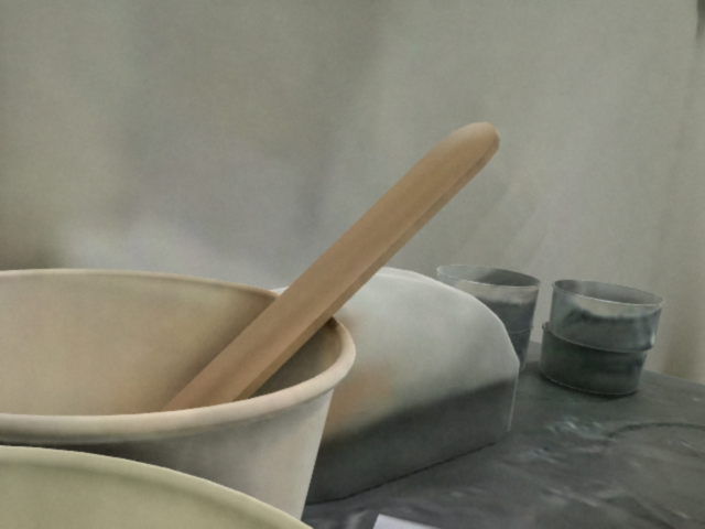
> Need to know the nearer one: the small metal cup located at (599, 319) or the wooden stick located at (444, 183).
the wooden stick
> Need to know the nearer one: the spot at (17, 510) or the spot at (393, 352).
the spot at (17, 510)
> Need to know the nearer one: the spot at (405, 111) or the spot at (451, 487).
the spot at (451, 487)
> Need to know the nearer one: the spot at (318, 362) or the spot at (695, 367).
the spot at (318, 362)
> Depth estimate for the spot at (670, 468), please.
21.9 centimeters
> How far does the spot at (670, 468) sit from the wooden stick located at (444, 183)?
15.1 centimeters
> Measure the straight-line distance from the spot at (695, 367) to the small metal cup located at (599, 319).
105.5 centimeters
